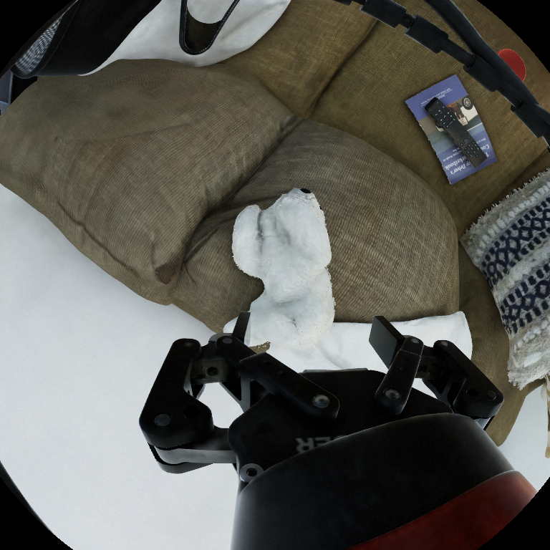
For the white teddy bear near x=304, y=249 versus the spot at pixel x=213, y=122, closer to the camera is the white teddy bear near x=304, y=249.
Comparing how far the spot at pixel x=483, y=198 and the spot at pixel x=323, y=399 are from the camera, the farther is the spot at pixel x=483, y=198.
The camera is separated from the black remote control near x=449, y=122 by 33 cm.
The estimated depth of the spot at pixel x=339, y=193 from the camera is 31 cm.
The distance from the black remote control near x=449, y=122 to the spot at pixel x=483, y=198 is 23 cm.
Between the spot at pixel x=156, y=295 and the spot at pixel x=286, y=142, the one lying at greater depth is the spot at pixel x=286, y=142.
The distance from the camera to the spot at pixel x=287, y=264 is 23 cm.
